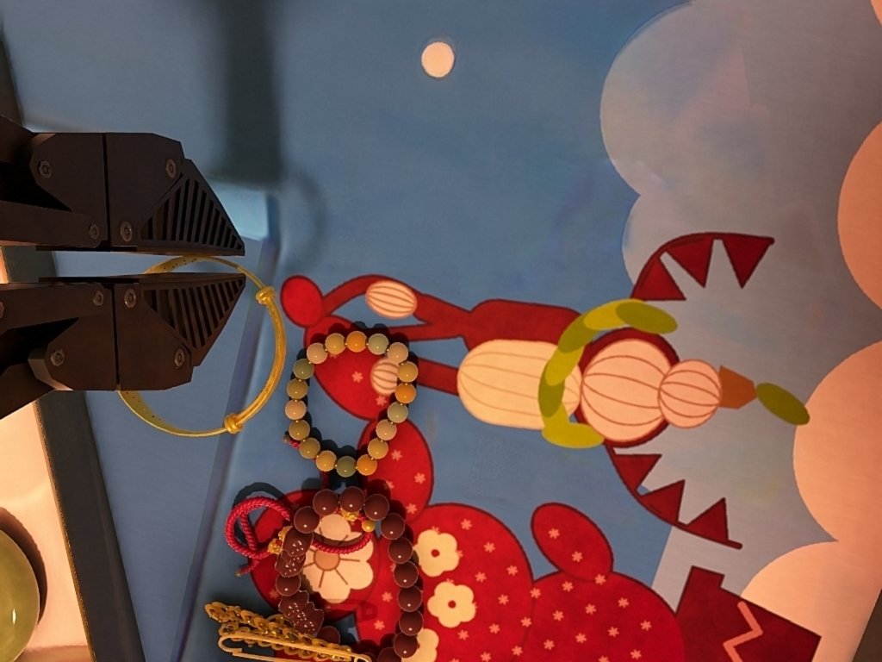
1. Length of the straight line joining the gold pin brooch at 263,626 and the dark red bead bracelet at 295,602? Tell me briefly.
Just about 1.0 inches.
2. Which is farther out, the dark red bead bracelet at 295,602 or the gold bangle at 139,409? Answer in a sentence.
The dark red bead bracelet is further away.
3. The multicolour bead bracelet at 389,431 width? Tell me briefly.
Somewhere near 2.0 inches.
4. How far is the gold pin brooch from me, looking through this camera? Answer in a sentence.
I'd estimate 10.7 inches.
